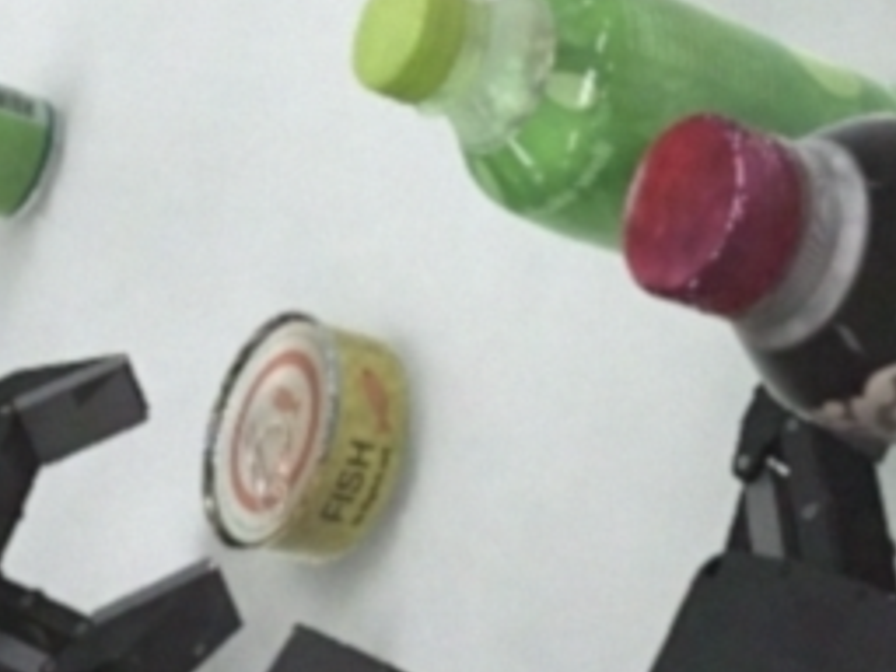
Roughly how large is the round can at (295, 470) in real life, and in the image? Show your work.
True span: about 7.4 cm
Endpoints: (268, 552), (344, 325)
Span in the image = sqrt((344 - 268)^2 + (552 - 325)^2) = 239 px
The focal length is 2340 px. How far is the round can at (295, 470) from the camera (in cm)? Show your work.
Depth = focal length * true span / span in the image = 2340 * 7.4 / 239 = 72.5 cm
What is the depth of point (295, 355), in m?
0.760
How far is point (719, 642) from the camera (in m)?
0.489
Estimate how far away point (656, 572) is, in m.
0.634
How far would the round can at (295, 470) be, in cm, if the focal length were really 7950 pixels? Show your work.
Depth = focal length * true span / span in the image = 7950 * 7.4 / 239 = 246.2 cm
